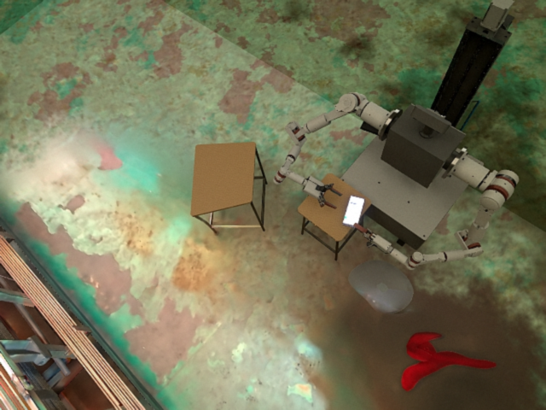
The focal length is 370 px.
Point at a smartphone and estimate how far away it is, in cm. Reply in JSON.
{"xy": [354, 213], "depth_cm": 190.7}
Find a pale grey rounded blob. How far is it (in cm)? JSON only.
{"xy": [385, 278], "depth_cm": 211.8}
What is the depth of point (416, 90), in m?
2.692
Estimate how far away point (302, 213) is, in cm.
198.8
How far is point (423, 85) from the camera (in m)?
2.701
